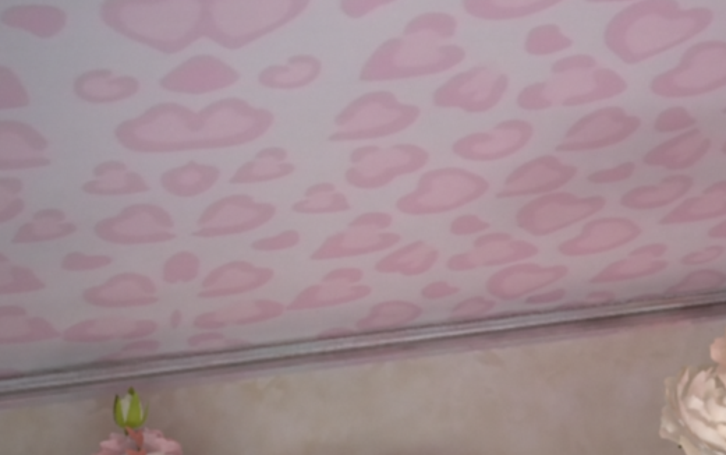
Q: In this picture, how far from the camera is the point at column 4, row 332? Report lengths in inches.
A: 52.1 in
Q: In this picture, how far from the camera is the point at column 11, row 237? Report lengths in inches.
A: 46.5 in
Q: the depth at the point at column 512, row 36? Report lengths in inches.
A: 41.8 in
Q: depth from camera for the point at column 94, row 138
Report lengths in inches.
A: 42.7 in
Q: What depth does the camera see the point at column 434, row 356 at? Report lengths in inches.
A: 56.8 in
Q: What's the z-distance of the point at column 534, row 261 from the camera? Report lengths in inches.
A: 54.9 in
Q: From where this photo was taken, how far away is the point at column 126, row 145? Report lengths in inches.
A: 43.3 in
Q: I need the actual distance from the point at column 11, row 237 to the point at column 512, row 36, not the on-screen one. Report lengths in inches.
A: 15.4 in
